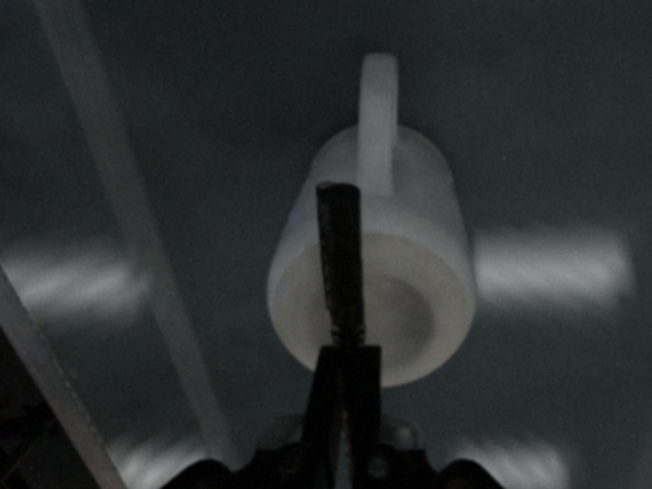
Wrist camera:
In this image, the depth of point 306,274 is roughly 6.1 inches.
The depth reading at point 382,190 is 6.3 inches.
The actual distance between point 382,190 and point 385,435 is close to 3.3 inches.
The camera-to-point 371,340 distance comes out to 6.6 inches.
